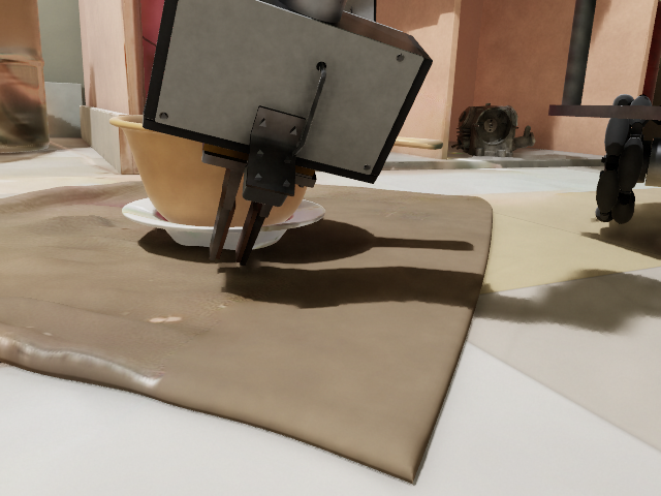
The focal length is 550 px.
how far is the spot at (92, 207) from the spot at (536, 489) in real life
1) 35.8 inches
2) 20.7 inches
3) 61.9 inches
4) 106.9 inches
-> 2) 20.7 inches
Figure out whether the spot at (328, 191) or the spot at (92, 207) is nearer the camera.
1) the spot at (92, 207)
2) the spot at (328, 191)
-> 1) the spot at (92, 207)
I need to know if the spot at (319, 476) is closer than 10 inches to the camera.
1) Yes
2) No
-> 1) Yes
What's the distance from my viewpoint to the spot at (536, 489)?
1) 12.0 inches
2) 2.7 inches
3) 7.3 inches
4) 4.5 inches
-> 3) 7.3 inches
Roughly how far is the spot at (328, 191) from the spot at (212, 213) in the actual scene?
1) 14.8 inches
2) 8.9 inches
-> 1) 14.8 inches
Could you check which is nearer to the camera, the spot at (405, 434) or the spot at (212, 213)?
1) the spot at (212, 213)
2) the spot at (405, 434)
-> 2) the spot at (405, 434)
